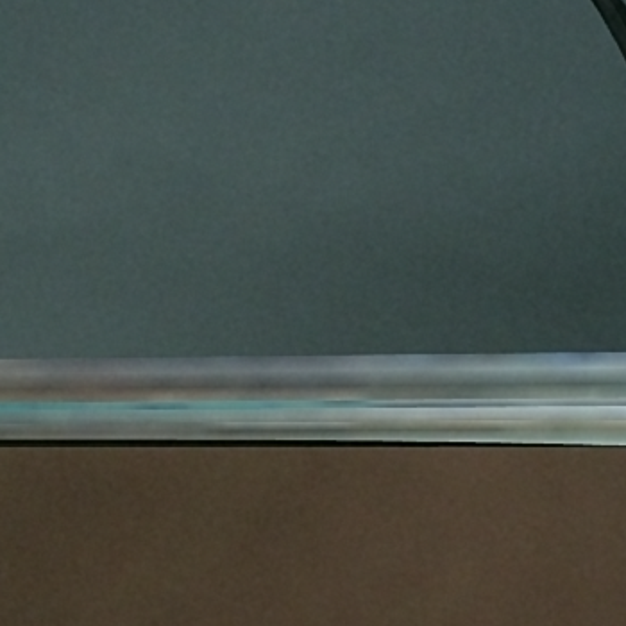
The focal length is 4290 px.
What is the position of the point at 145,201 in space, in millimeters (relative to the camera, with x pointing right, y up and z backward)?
(-58, 39, -1479)

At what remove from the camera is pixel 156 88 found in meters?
1.502

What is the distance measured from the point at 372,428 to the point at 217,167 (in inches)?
37.28

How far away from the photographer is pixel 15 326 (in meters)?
1.466

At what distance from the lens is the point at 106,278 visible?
146.6cm

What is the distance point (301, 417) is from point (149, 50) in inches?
38.50

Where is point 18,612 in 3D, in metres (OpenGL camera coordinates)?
(-0.036, -0.037, -0.527)

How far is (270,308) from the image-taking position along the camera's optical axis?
1.443 m

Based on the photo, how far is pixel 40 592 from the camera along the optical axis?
1.730 ft

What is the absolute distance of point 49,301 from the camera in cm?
146.7

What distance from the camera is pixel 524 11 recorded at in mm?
1479

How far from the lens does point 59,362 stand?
551 millimetres

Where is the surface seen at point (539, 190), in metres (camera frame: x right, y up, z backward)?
(0.076, 0.041, -1.440)

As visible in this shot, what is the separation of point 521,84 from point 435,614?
96.0 centimetres

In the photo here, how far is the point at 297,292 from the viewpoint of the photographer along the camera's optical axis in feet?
4.737
